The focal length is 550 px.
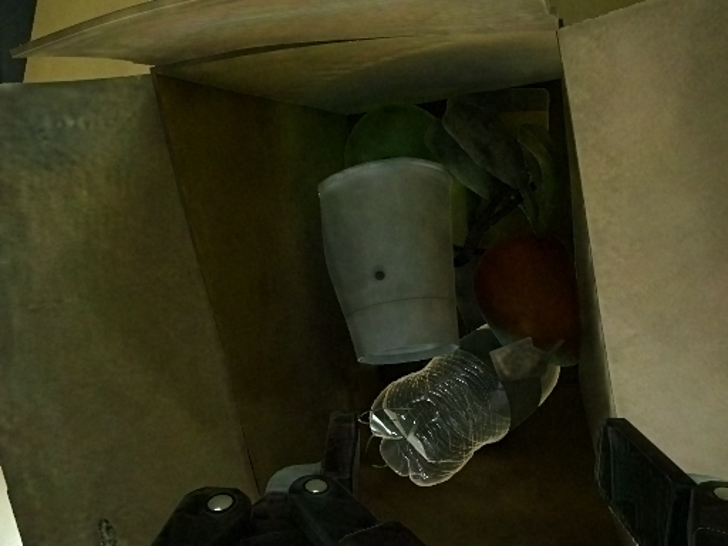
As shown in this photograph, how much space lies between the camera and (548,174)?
0.944ft

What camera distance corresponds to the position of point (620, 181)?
0.177m

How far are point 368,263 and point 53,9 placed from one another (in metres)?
0.416

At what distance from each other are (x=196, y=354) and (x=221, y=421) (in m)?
0.033

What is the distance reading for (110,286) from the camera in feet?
0.737

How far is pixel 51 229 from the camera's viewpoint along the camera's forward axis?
0.701ft

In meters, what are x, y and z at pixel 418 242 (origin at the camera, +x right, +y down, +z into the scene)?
(0.030, -0.017, 0.305)

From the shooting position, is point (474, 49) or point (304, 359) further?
point (304, 359)

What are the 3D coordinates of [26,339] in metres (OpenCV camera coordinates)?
(-0.127, 0.025, 0.207)

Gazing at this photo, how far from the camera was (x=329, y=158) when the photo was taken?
39.2 cm

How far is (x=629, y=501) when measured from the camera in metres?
0.138

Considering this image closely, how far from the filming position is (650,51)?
161 mm

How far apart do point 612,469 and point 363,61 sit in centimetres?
18.1

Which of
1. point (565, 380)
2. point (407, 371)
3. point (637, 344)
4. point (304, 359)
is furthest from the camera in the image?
point (407, 371)

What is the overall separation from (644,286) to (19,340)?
223 mm

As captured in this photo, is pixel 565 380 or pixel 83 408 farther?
pixel 565 380

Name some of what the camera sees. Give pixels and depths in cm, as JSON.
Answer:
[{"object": "cup", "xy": [413, 231], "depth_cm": 30.6}]

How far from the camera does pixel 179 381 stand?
0.784ft
